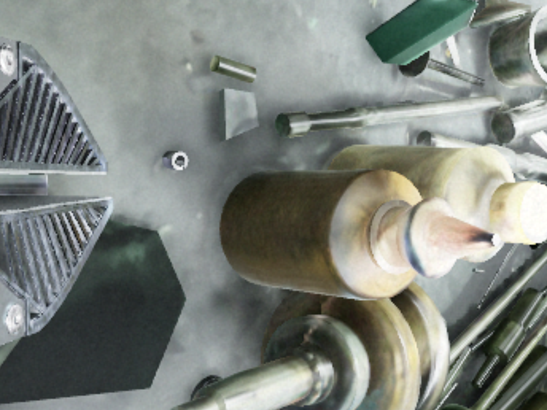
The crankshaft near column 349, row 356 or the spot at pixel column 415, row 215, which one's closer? That would be the spot at pixel column 415, row 215.
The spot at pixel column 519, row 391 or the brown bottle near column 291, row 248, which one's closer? That would be the brown bottle near column 291, row 248.
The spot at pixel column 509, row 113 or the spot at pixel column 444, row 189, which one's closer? That would be the spot at pixel column 444, row 189.
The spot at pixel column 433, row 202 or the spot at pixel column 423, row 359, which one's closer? That would be the spot at pixel column 433, row 202.
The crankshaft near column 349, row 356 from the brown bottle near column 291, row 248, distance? Close to 59 mm.
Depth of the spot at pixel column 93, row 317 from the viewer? The depth is 337 mm.
